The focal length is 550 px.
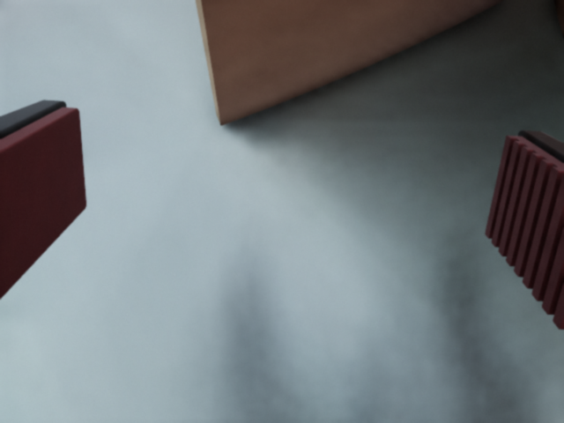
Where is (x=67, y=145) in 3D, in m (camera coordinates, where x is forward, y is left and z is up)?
(0.104, 0.040, 0.012)

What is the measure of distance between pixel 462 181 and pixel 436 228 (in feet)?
0.087

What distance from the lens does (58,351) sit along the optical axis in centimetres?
24.8

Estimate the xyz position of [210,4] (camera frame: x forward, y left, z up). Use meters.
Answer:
(0.154, 0.020, 0.057)

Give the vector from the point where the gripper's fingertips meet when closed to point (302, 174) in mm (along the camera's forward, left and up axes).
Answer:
(140, -8, 5)

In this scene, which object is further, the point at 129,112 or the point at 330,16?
the point at 129,112

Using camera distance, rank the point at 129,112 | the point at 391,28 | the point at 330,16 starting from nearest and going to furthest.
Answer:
1. the point at 330,16
2. the point at 391,28
3. the point at 129,112

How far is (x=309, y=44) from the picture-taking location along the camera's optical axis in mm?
215

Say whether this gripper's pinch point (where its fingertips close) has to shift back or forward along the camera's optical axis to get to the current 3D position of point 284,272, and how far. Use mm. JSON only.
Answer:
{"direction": "forward", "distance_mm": 134}

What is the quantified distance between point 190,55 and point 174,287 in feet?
0.365

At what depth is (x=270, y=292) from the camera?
10.14 inches

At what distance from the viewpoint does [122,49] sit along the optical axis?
266 millimetres

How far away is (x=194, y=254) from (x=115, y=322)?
47mm

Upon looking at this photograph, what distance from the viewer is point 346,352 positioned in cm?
25.6

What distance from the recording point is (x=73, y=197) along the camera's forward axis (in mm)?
109

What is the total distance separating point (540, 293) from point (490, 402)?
19.2 centimetres

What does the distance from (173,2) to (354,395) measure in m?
0.206

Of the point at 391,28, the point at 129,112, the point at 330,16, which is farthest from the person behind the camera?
the point at 129,112

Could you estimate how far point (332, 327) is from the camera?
25.7 cm

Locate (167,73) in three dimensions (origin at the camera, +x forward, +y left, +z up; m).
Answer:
(0.266, 0.055, 0.066)

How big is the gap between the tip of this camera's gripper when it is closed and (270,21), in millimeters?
75

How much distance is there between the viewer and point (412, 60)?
27.6cm

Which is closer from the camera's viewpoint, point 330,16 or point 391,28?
point 330,16

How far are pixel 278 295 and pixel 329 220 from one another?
0.042m

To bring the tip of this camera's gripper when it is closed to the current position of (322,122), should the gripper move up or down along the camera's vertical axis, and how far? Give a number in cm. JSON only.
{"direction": "up", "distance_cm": 3.0}

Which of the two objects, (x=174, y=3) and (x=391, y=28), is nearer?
(x=391, y=28)

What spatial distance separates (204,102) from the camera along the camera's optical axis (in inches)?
10.46
